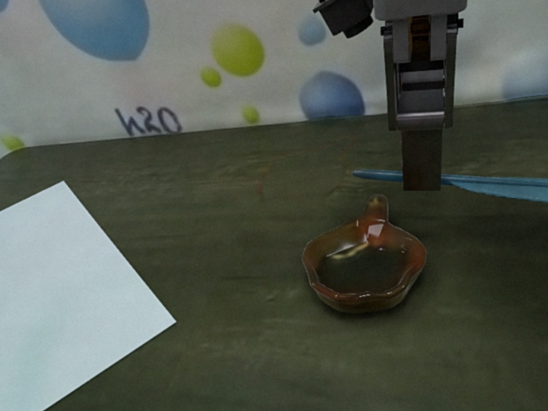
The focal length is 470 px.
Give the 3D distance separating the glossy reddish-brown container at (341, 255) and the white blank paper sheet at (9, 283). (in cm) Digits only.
28.1
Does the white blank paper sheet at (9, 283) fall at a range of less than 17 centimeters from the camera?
No
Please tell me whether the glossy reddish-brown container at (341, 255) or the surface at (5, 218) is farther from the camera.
surface at (5, 218)
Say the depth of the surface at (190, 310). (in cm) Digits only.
32.6
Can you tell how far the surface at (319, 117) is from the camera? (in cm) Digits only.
52.2
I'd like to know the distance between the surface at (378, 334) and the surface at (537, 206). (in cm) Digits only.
15.6
